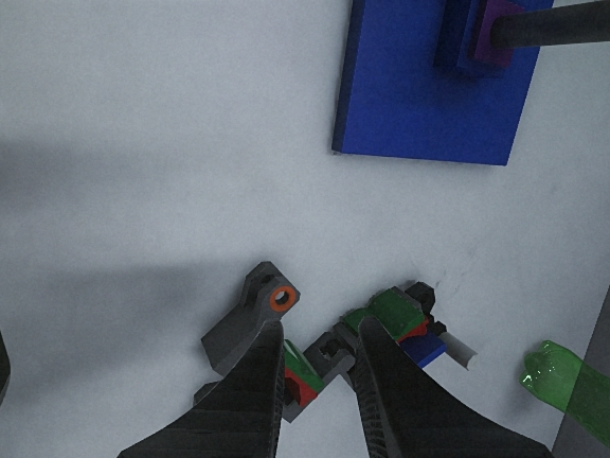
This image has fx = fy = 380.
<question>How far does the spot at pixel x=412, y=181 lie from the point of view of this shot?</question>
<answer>257 mm.</answer>
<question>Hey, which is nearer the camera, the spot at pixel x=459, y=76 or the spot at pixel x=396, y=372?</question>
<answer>The spot at pixel x=396, y=372, by the look of it.</answer>
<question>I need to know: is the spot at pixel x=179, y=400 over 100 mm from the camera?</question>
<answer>Yes</answer>
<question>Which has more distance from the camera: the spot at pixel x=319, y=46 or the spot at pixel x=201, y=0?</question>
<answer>Probably the spot at pixel x=319, y=46.</answer>
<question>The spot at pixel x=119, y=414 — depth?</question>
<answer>215 mm.</answer>
